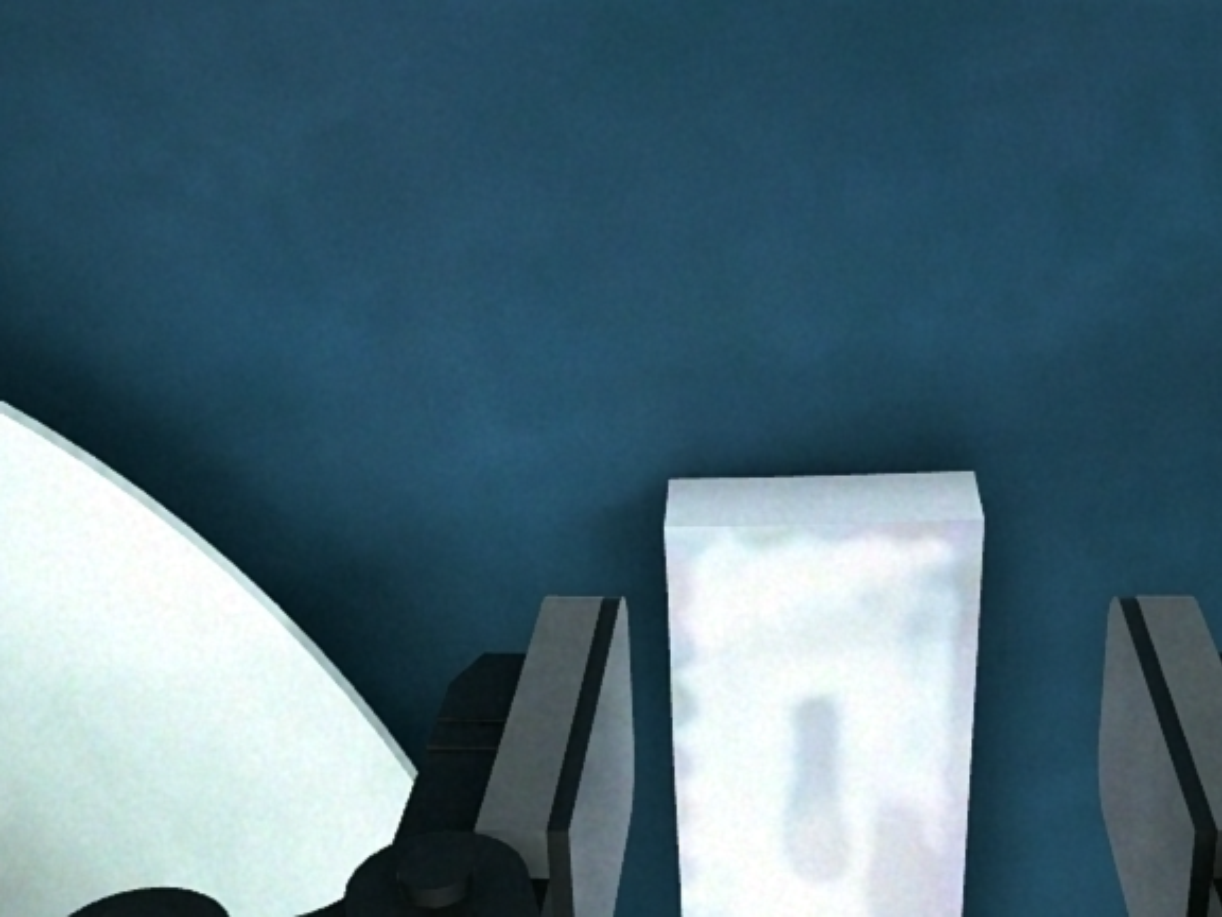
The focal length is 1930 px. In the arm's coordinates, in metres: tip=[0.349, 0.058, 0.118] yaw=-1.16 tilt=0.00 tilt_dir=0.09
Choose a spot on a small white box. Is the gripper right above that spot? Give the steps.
Small white box: at (841, 576)
Going straight down, the gripper lands at: (862, 585)
Offset right in the image ≈ -0.003 m
Offset up in the image ≈ 0.001 m
Image right, in the arm's axes = (cos(yaw), sin(yaw)) = (cos(-1.16), sin(-1.16)) = (0.399, -0.917)
Image up, in the arm's axes = (-sin(yaw), cos(yaw)) = (0.917, 0.399)
Move = offset right × image right + offset up × image up = -0.003 × (0.399, -0.917) + 0.001 × (0.917, 0.399) = (0.000, 0.003) m
Target = tip + move = (0.349, 0.058) + (0.000, 0.003) = (0.349, 0.061) m
Length of the move = √(0.000² + 0.003²) = 0.003 m
Lined up (within 0.02 m)? 0.003 < 0.02, so yes
